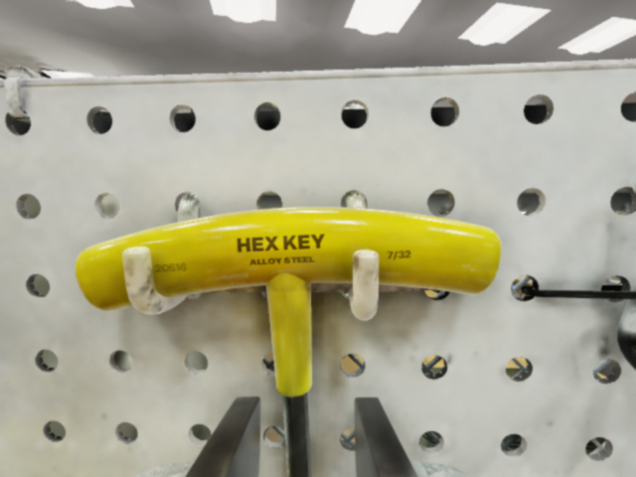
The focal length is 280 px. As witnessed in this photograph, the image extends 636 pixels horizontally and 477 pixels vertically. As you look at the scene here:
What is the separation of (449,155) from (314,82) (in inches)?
1.72

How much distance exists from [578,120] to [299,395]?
10.6 cm

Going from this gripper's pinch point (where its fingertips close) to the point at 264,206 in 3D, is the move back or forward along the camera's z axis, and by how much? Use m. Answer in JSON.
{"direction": "forward", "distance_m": 0.211}

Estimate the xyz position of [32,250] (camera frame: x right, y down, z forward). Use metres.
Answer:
(-0.091, 0.004, 0.090)

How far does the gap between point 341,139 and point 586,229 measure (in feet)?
0.24

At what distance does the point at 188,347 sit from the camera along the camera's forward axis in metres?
0.09

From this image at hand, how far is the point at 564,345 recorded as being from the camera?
0.09 meters

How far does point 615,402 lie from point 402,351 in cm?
6.5

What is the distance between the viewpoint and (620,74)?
2.99 inches

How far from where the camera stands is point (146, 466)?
96 mm

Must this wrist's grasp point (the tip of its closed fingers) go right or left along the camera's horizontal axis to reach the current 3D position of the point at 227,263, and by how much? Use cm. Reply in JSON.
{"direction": "left", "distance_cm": 1.8}

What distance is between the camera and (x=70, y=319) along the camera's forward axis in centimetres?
9.2

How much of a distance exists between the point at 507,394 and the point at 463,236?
2.29 inches

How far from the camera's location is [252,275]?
2.67 inches

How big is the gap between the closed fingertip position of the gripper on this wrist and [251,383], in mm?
23

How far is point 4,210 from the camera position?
0.290 feet

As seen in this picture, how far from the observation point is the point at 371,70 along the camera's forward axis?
0.261ft

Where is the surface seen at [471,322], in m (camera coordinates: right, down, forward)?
(0.047, 0.025, 0.086)

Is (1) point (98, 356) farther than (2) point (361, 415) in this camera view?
Yes

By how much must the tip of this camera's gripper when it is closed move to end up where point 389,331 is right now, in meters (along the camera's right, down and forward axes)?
(0.025, -0.028, 0.005)

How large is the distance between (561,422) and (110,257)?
13.7cm

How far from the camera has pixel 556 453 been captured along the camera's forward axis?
8.8 cm

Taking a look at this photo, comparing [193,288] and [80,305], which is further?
[80,305]

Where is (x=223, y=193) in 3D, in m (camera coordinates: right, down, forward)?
(-0.029, -0.014, 0.085)
